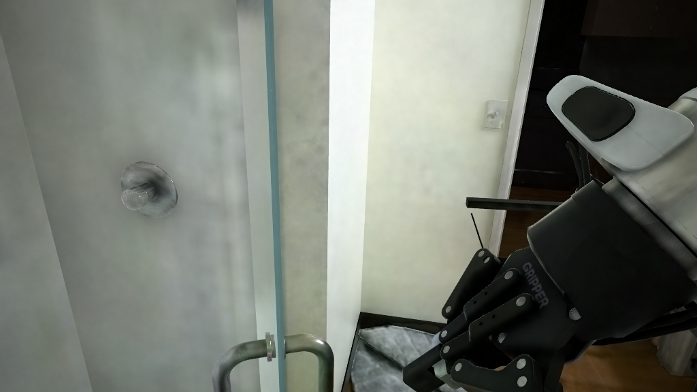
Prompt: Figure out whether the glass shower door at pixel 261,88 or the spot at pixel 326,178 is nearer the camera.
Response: glass shower door at pixel 261,88

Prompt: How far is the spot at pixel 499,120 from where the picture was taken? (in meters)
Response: 1.716

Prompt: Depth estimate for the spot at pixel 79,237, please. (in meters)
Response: 1.301

